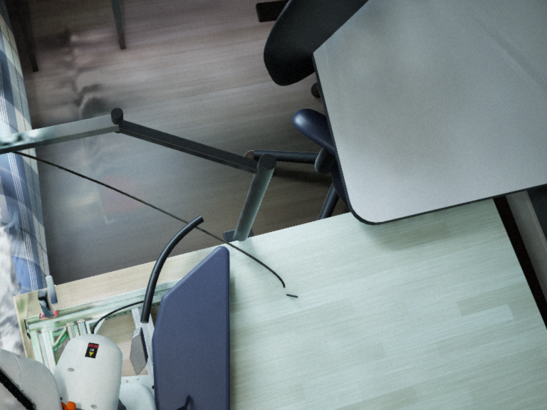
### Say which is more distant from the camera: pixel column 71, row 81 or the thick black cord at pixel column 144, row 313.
pixel column 71, row 81

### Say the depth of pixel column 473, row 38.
around 2.04 m

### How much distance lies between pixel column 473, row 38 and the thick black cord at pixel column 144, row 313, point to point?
around 1.11 m

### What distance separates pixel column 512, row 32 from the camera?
around 2.06 m

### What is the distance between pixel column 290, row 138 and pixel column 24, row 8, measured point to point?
around 1.03 m

